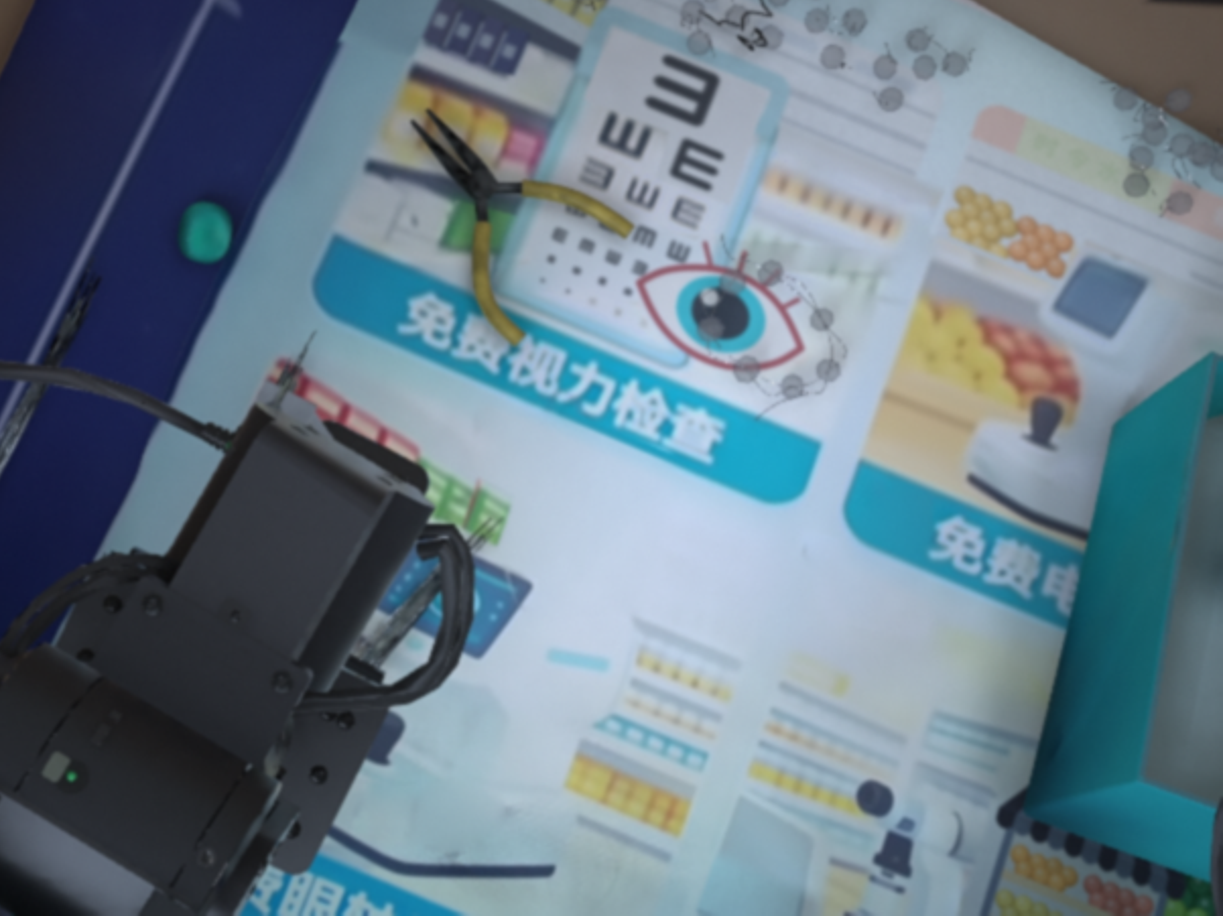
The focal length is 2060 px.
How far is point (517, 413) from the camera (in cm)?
97.3
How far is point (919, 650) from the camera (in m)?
0.961
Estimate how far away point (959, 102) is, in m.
1.046
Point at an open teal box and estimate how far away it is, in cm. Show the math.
Position in the image: (1138, 520)
Edge pixels: (1116, 848), (1166, 383)
Size in the image = √((1166 - 1116)² + (848 - 383)²) = 468 px
Physical size ≈ 21.1 cm
Depth = focal length × physical size / size in the image = 2060 × 21.1 / 468 = 92.9 cm
